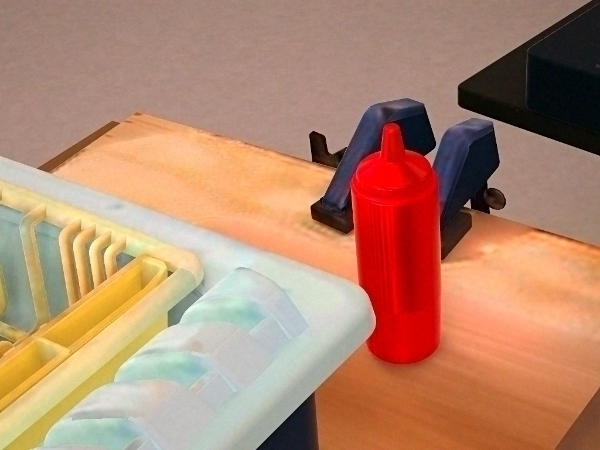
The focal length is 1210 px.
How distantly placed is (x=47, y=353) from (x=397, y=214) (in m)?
0.14

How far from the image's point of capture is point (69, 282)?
46.7cm

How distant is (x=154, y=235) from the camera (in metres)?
0.46

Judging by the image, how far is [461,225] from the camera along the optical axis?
22.97 inches

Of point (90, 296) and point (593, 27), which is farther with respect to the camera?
point (593, 27)

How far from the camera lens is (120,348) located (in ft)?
1.33

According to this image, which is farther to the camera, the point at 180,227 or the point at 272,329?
the point at 180,227

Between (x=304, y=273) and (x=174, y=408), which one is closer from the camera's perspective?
(x=174, y=408)

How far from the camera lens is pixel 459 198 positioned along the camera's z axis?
1.923ft

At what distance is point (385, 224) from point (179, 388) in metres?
0.13

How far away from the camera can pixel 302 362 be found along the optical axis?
0.40 metres

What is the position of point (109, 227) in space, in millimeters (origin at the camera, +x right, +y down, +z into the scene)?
(-72, 1, 456)

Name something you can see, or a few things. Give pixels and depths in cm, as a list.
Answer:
- red squeeze bottle (400,214): 46.7 cm

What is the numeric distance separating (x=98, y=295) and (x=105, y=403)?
7.4 centimetres

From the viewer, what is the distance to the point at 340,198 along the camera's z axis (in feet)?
1.96

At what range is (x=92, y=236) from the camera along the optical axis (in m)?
0.46

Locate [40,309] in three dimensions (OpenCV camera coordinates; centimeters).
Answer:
(-10.5, 3.4, 48.8)

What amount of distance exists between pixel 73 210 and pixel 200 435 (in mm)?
134
